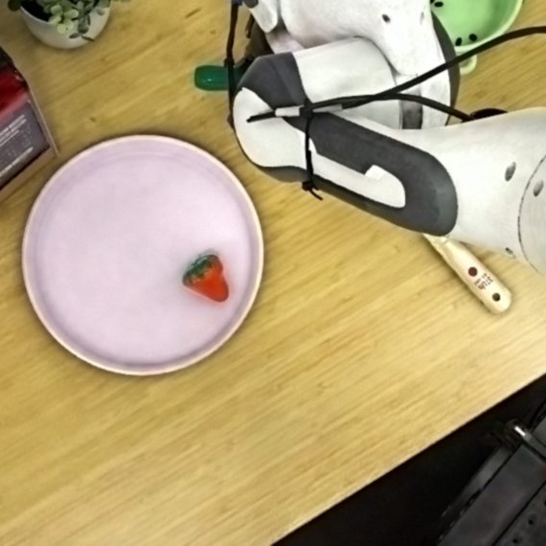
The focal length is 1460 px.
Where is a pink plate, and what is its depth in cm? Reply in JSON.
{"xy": [83, 266], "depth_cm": 150.5}
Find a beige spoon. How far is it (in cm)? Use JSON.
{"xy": [500, 295], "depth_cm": 150.6}
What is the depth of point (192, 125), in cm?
154.3
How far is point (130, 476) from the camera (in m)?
1.465
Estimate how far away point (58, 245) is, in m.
1.508
